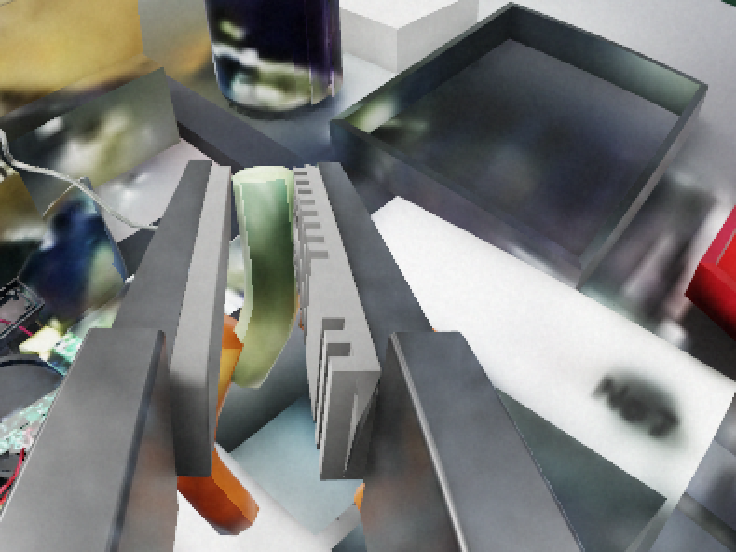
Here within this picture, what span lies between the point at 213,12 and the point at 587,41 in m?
0.363

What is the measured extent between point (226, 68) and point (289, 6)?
86 millimetres

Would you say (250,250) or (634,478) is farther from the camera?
(634,478)

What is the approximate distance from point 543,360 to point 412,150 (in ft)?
1.140

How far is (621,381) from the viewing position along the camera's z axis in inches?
6.86

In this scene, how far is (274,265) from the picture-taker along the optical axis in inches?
3.65

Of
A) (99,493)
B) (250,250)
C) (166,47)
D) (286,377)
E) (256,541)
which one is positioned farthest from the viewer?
(166,47)

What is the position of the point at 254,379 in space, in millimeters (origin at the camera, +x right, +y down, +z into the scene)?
(-19, 17, 102)

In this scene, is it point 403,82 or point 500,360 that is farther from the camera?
point 403,82

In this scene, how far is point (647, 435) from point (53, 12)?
1.532ft

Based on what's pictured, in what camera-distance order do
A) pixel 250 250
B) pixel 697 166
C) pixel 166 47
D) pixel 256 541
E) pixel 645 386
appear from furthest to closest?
pixel 166 47
pixel 697 166
pixel 645 386
pixel 256 541
pixel 250 250

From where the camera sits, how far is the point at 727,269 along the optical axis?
1.357ft

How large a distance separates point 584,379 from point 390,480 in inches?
5.75

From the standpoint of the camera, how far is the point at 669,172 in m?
0.499

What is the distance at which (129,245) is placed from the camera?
0.434 metres

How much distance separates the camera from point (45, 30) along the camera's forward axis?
1.338ft

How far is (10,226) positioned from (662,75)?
573mm

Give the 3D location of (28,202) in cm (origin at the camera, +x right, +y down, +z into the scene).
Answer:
(-23.4, -4.9, 38.7)

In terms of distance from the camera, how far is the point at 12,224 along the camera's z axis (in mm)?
382

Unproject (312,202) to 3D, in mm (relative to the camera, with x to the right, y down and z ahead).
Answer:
(-7, -10, 81)

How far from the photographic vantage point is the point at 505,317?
7.57 inches

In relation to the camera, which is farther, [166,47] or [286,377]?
[166,47]

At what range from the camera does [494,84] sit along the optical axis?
57.4 cm
